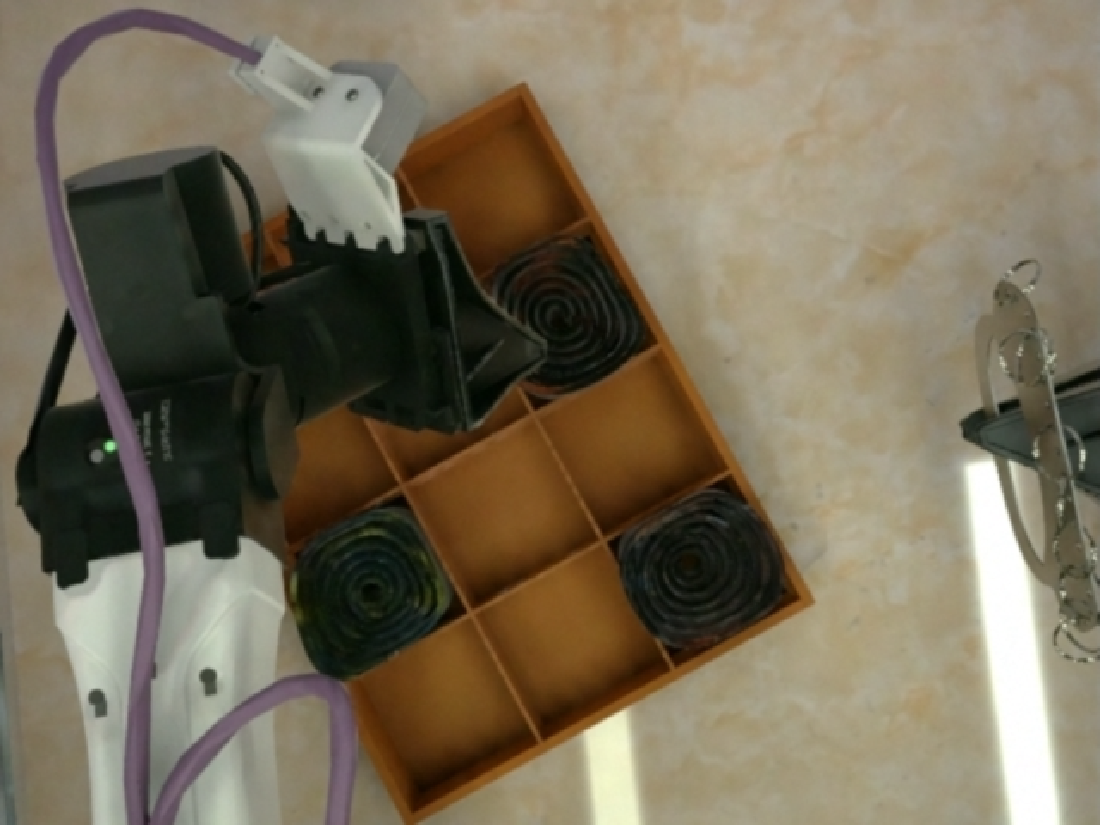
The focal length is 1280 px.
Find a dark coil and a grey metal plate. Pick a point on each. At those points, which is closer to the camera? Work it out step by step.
Dark coil: at (574, 277), depth: about 72.0 cm
Grey metal plate: at (1054, 487), depth: about 52.5 cm
Depths: 52.5 < 72.0
Answer: grey metal plate
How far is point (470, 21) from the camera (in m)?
0.80
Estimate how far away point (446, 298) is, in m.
0.55
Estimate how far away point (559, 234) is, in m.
0.74
